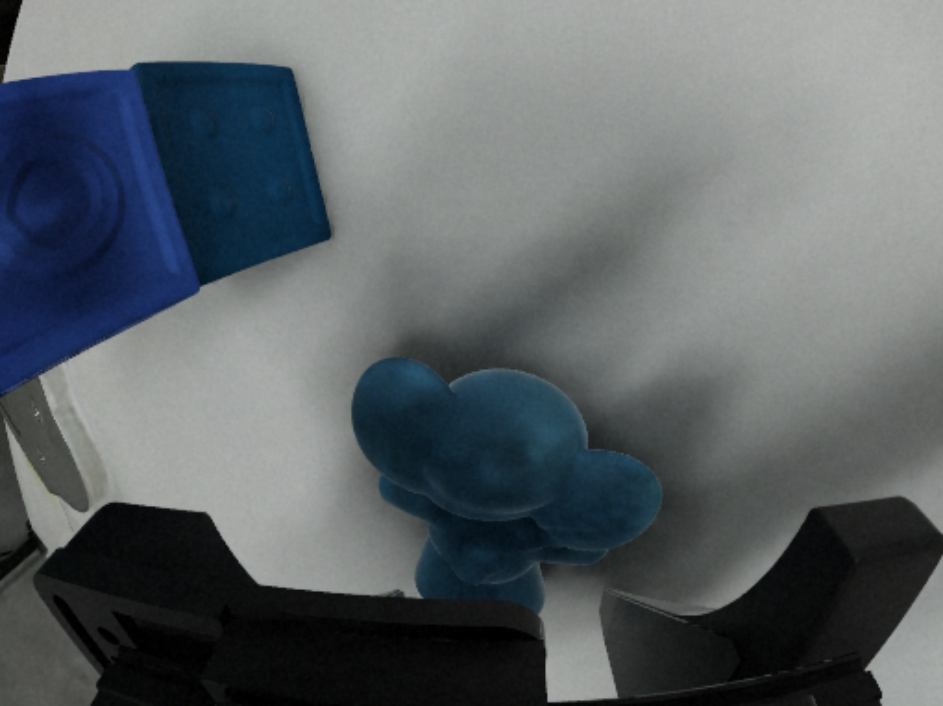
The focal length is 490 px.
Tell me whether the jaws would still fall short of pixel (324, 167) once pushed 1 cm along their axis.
Yes.
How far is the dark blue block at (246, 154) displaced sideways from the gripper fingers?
Left 6.7 cm.
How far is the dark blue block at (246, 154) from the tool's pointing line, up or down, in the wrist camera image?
Up 13.7 cm.
